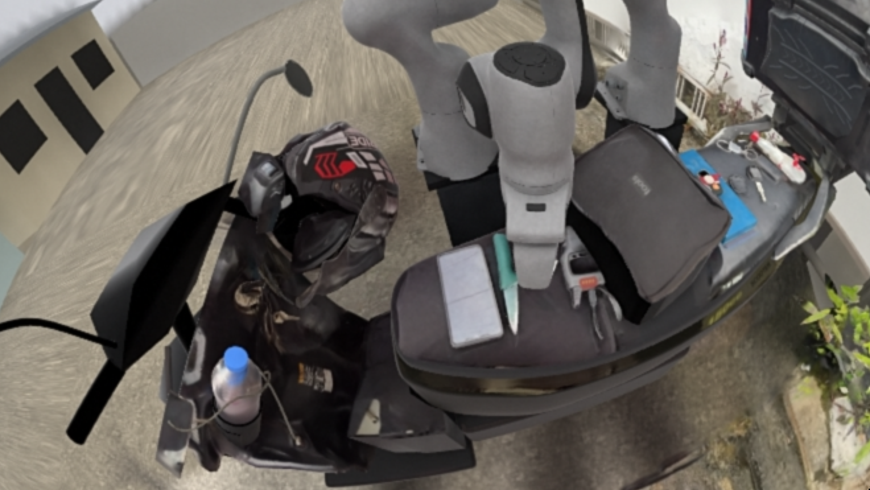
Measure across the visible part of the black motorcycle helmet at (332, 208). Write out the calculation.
Actual size ≈ 29.3 cm
Opposite edges: (319, 294), (346, 121)
Size in pixels = √((346 − 319)² + (294 − 121)²) = 175 px
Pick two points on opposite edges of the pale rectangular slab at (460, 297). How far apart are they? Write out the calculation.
Actual size ≈ 7.7 cm
Opposite edges: (443, 302), (493, 289)
Size in pixels = √((493 − 443)² + (302 − 289)²) = 52 px
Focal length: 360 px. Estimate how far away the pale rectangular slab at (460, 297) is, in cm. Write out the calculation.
Distance = focal length × actual size / size in pixels = 360 × 7.7 / 52 = 53.3 cm
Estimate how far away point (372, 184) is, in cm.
59.7
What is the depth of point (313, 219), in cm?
56.9
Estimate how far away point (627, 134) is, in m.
0.453
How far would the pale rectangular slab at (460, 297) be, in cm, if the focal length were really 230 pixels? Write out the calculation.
Distance = focal length × actual size / size in pixels = 230 × 7.7 / 52 = 34.1 cm
